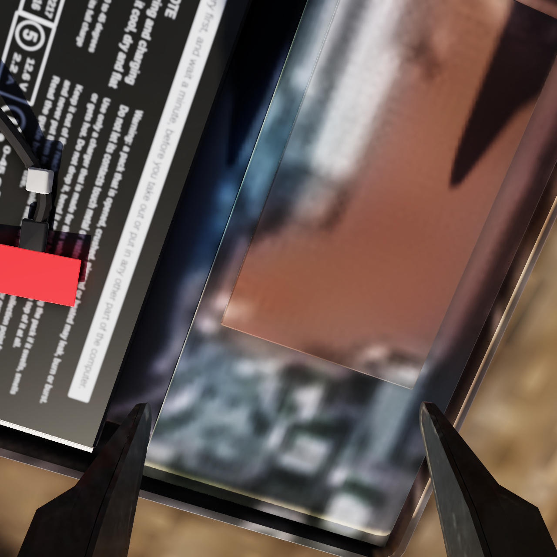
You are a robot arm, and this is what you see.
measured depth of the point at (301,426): 0.175 metres.
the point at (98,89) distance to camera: 0.150 metres.
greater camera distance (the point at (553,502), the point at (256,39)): The point at (553,502).
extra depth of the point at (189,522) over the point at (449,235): 0.032 metres.
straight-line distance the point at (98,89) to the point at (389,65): 0.080 metres.
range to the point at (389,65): 0.154 metres.
